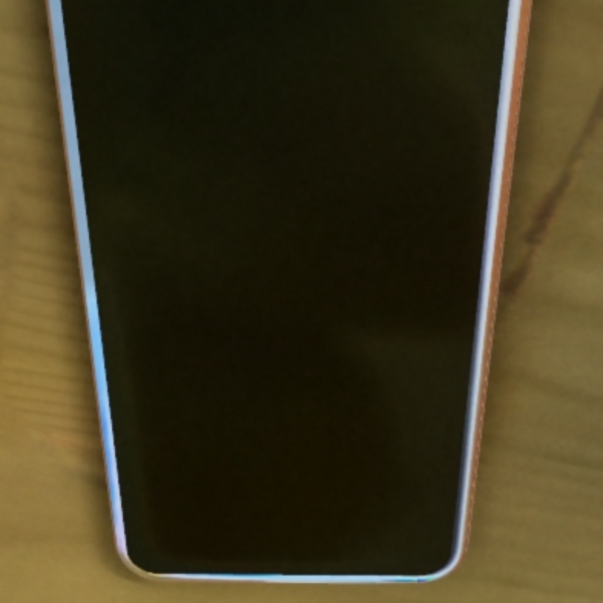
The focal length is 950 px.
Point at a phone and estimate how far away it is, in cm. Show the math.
Position in the image: (221, 289)
Endpoints: (78, 262), (501, 262)
Size in pixels = 501 - 78 = 423 px
True size ~ 8.0 cm
Distance = focal length * true size / size in pixels = 950 * 8.0 / 423 = 18.0 cm
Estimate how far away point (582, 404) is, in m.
0.207
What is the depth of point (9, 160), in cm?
18.0
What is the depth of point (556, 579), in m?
0.233
